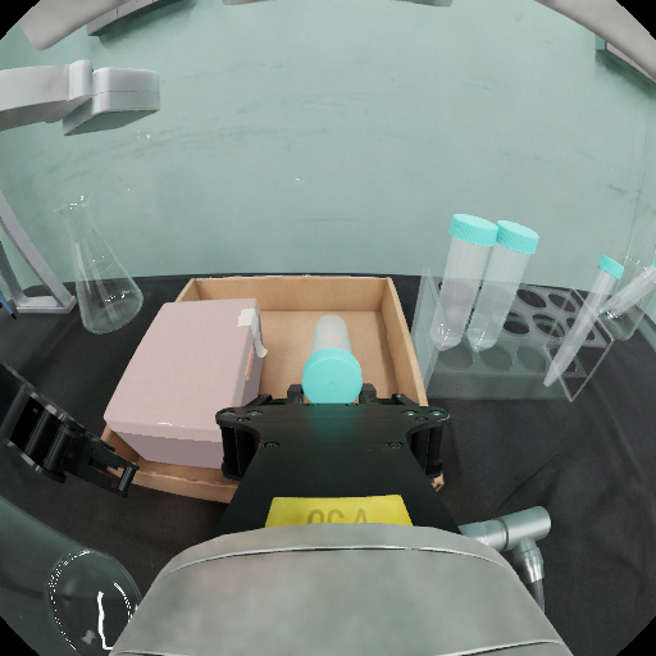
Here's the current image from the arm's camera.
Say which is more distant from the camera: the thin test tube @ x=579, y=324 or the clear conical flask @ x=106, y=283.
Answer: The clear conical flask
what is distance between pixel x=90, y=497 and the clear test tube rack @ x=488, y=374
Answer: 11.8 inches
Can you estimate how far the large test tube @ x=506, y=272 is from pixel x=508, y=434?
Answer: 4.7 inches
